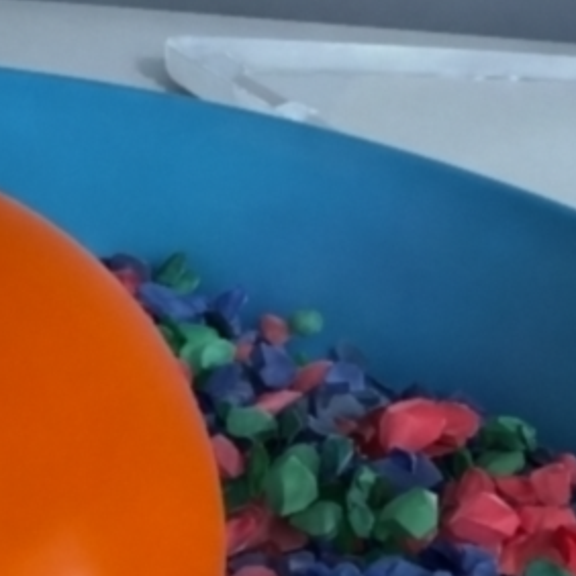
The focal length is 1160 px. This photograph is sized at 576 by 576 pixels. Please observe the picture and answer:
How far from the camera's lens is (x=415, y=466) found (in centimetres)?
12.5

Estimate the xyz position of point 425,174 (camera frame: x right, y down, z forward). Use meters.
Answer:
(0.018, -0.015, 0.154)

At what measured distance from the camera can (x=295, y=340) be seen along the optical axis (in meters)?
0.16

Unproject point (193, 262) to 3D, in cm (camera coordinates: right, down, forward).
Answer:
(-1.3, -0.3, 16.1)

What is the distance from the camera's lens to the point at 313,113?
1.374 feet

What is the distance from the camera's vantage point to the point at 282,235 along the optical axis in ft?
0.52

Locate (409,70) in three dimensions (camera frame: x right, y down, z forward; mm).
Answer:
(55, -97, 534)

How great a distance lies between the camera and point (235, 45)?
484 millimetres

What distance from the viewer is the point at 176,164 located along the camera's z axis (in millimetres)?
162

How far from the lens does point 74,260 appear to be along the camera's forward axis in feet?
0.22

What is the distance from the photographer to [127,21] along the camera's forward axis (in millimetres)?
555

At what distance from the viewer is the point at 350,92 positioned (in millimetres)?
458

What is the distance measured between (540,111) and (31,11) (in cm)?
23.2

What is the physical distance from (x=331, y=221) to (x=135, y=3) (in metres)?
0.46
